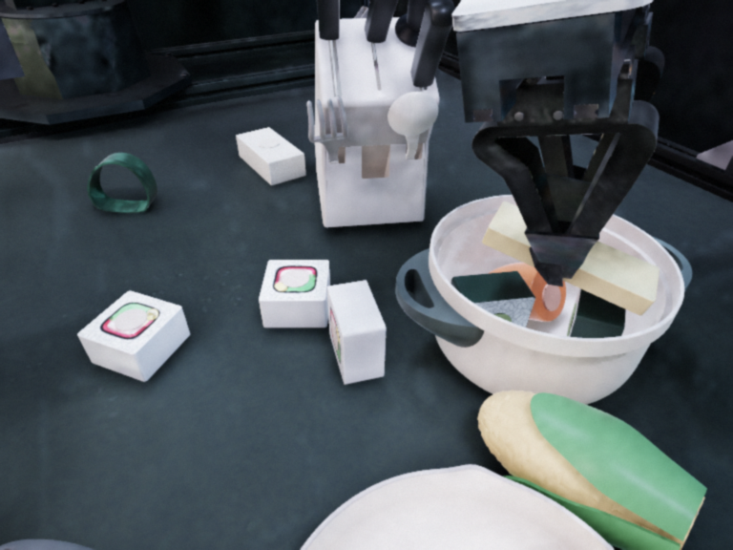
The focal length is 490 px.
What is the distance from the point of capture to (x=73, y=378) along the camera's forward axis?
0.248 m

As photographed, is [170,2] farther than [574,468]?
Yes

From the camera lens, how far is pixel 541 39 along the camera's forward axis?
0.355 ft

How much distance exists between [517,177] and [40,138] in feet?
1.618

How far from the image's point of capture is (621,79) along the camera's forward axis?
5.31 inches

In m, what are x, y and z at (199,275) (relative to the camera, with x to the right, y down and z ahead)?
(-0.107, 0.000, 0.314)

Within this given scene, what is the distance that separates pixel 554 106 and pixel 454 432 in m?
0.147

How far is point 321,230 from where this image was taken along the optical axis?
1.165 feet

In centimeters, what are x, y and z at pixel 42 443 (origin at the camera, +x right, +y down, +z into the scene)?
(-14.6, 7.6, 21.9)

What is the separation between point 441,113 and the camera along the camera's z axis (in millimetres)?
538

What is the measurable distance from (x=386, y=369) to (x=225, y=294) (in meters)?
0.113

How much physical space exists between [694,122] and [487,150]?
360 millimetres

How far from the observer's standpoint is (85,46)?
46.5 centimetres

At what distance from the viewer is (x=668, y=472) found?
0.165 m

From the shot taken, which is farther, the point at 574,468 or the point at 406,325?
the point at 406,325

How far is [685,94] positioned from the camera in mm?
419
